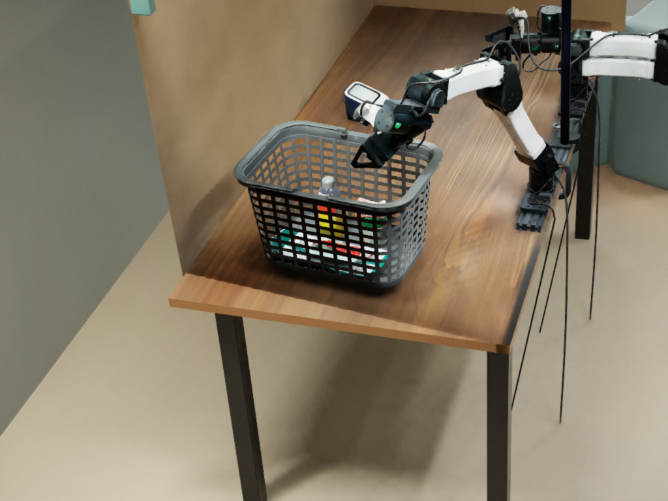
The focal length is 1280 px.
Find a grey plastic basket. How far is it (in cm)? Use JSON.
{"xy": [407, 254], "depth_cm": 294.0}
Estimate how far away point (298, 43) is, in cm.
365.4
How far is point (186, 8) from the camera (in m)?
2.901
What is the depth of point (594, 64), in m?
3.516
